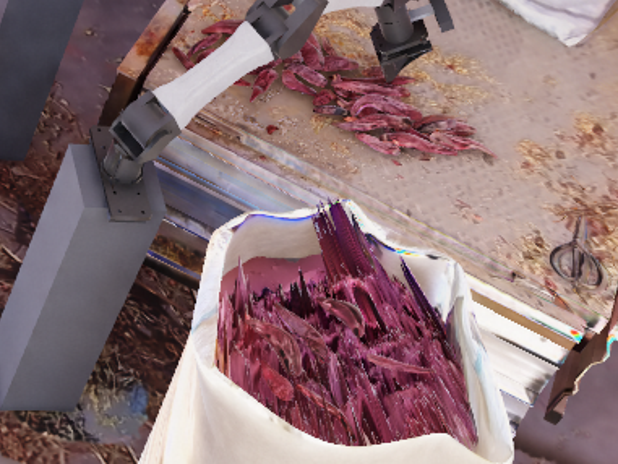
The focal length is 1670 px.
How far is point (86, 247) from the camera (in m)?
2.764
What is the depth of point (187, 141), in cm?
294.7
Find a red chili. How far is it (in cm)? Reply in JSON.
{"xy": [273, 375], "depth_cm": 259.6}
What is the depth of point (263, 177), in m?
2.952
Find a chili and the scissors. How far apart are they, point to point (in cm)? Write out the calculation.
Chili: at (406, 124), depth ≈ 312.5 cm
Scissors: at (596, 263), depth ≈ 312.1 cm
Difference in the image plane ≈ 44.1 cm
Depth difference = 312.5 - 312.1 = 0.4 cm
Total distance = √(difference in the image plane² + depth difference²) = √(44.1² + 0.4²) = 44.1 cm
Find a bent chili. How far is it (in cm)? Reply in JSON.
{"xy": [401, 107], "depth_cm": 314.1}
